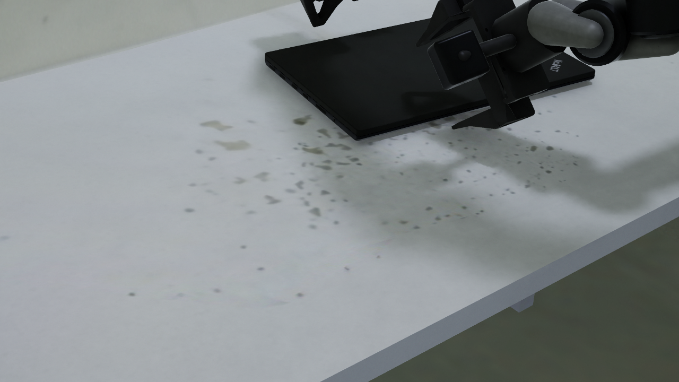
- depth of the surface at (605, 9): 88 centimetres
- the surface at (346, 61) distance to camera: 115 centimetres
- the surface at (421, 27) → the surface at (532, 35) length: 32 centimetres
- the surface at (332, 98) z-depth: 107 centimetres
